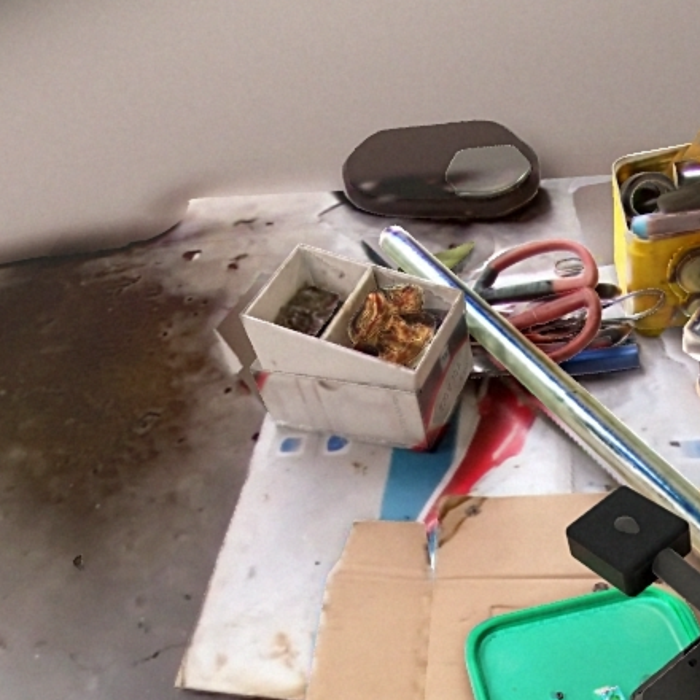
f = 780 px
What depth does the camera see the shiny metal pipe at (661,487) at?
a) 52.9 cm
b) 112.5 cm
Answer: a)
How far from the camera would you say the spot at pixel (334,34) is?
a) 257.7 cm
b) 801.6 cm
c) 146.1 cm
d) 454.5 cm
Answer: c)
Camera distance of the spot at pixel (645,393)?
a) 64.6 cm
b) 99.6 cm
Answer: a)
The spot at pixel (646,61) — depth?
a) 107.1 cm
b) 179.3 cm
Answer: a)
